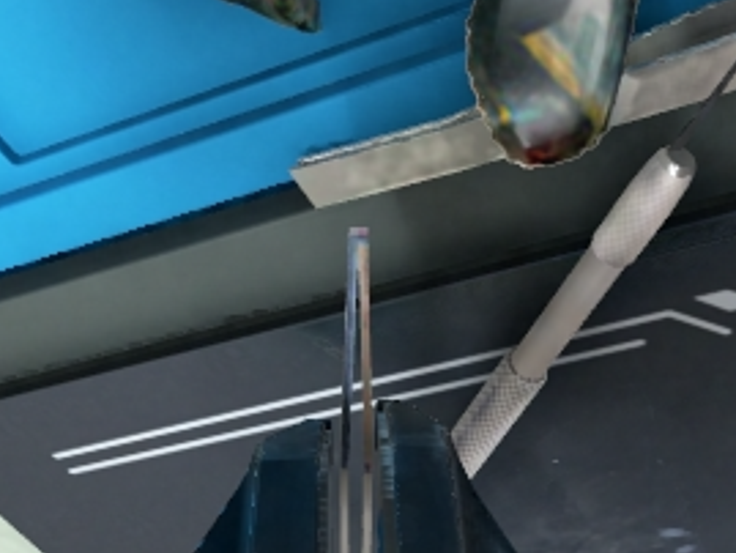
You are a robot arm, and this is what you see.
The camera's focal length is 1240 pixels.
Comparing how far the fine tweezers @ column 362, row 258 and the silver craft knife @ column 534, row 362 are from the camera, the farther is the silver craft knife.
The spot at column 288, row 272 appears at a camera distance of twenty-two centimetres.
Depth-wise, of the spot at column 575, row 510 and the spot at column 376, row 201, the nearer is the spot at column 376, row 201.
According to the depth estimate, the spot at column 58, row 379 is twenty-four centimetres from the camera.
